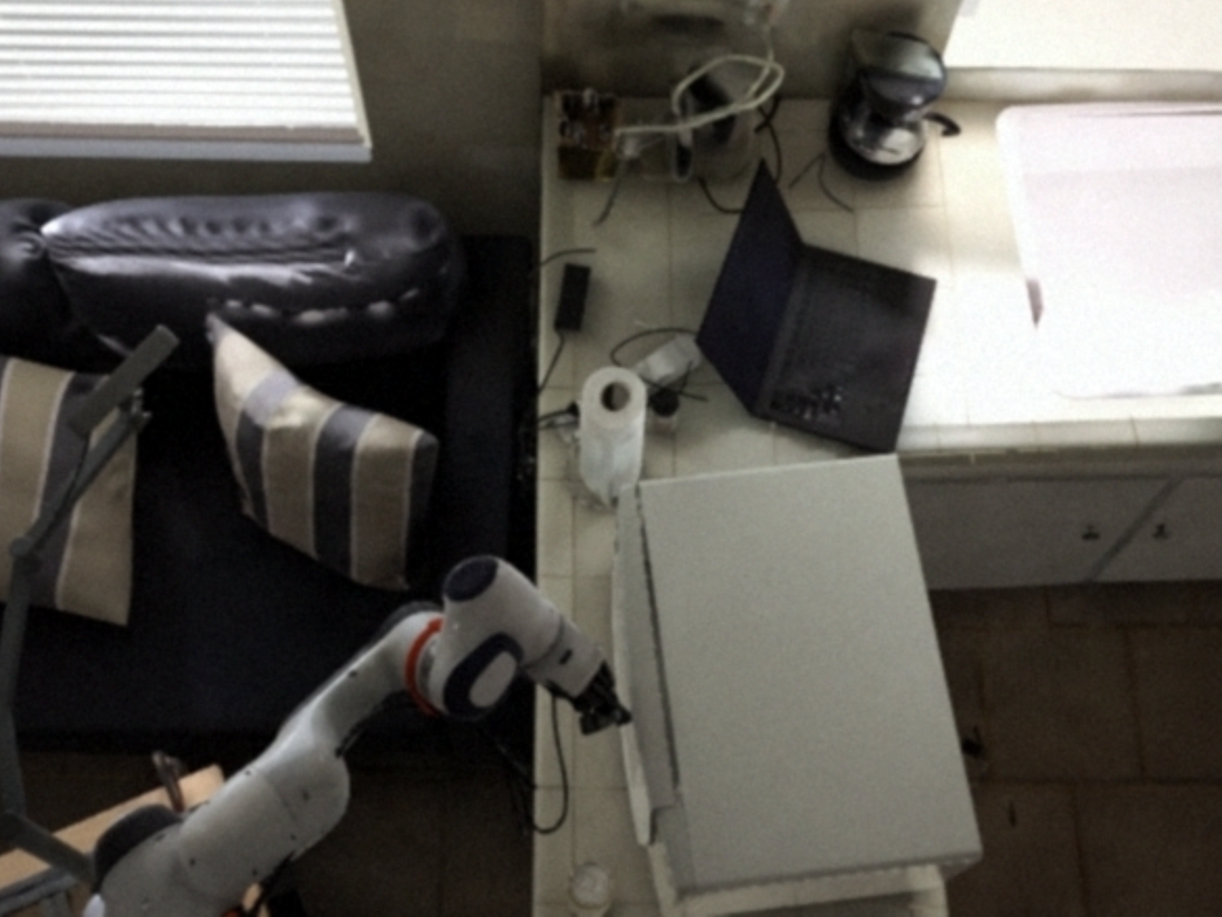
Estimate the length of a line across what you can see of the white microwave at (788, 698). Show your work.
Actual size ≈ 55.3 cm
Edge pixels: (759, 468), (815, 902)
Size in the image = √((815 - 759)² + (902 - 468)²) = 438 px
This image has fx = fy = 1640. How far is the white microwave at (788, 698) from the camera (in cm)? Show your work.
Distance from the camera = focal length · actual size / size in the image = 1640 · 55.3 / 438 = 207.1 cm
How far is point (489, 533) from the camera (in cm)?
281.0
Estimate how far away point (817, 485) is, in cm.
218.0
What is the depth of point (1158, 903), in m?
3.13
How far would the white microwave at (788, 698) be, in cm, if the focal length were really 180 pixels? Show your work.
Distance from the camera = focal length · actual size / size in the image = 180 · 55.3 / 438 = 22.7 cm
